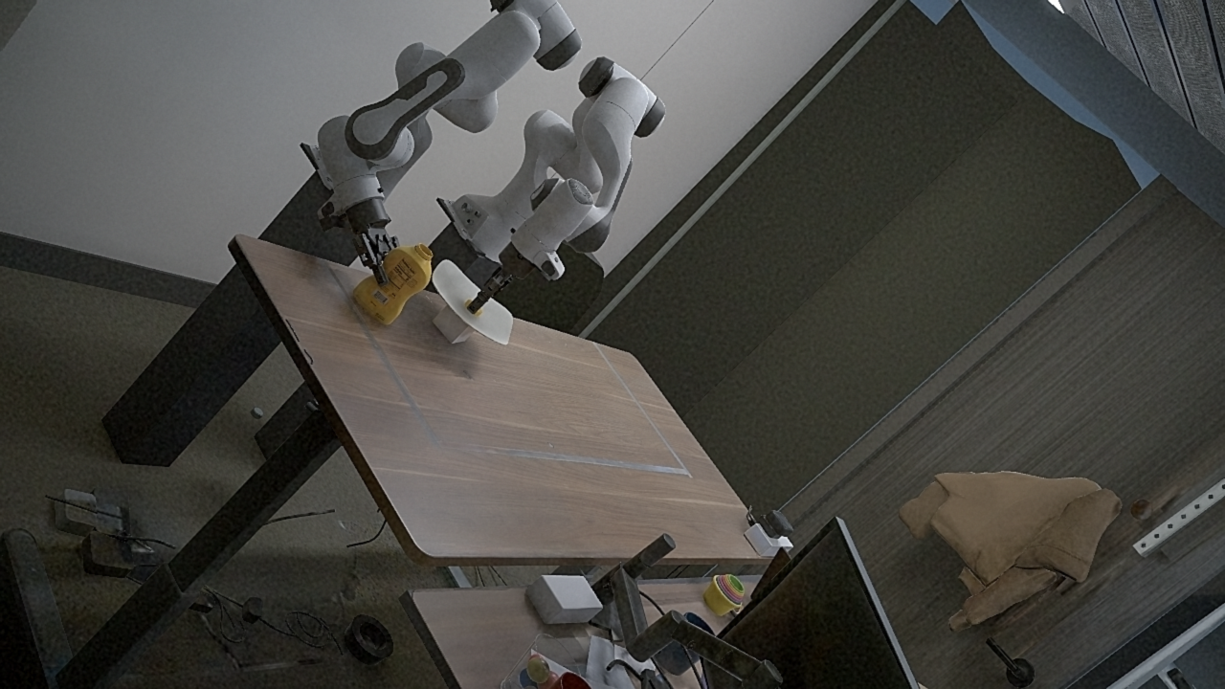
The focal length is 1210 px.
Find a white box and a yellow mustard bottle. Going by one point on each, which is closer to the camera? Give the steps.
White box: pixel (560, 602), depth ≈ 210.7 cm
Yellow mustard bottle: pixel (412, 266), depth ≈ 233.0 cm
Depths: 210.7 < 233.0
Answer: white box
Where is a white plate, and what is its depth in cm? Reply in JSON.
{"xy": [493, 325], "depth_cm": 260.3}
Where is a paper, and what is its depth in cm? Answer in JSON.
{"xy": [600, 646], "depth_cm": 219.8}
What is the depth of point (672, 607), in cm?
255.3
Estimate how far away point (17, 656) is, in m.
2.307
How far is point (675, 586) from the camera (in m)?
2.642
